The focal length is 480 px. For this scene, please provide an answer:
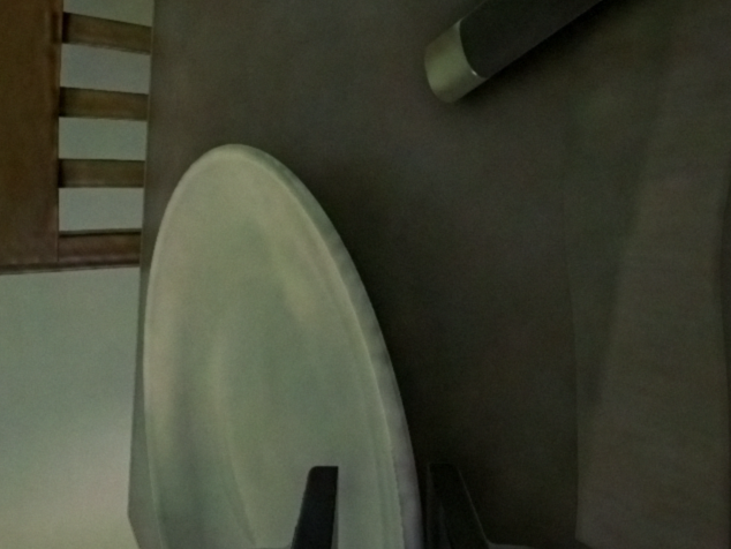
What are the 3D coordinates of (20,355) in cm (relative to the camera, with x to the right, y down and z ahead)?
(-74.5, 16.8, 105.0)

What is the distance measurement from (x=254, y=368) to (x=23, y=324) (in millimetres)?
1105

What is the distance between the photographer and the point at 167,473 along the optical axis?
0.24 meters

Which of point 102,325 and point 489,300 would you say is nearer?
point 489,300

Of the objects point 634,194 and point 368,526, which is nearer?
point 634,194

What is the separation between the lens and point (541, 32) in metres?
0.09

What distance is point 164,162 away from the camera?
305 millimetres

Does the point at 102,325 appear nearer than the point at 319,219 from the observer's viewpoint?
No

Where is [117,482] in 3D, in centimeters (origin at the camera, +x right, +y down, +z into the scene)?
(-62.2, 51.0, 125.5)

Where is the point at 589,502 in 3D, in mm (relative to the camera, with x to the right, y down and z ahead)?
(42, 42, 96)

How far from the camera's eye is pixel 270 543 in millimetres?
179

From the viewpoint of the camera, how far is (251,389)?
0.598 ft

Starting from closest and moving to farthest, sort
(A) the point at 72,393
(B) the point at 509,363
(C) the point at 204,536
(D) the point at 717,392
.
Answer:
(D) the point at 717,392, (B) the point at 509,363, (C) the point at 204,536, (A) the point at 72,393

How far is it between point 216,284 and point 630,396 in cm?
16.7

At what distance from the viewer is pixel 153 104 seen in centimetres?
32.1

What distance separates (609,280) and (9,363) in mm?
1261

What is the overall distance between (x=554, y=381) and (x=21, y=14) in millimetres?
472

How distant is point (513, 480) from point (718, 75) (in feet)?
0.28

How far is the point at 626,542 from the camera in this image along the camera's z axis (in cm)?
9.1

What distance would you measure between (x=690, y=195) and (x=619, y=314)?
24 mm

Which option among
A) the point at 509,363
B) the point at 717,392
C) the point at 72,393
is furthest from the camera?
the point at 72,393

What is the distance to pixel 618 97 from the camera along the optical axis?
0.09 m

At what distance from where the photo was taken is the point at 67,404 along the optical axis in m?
1.14
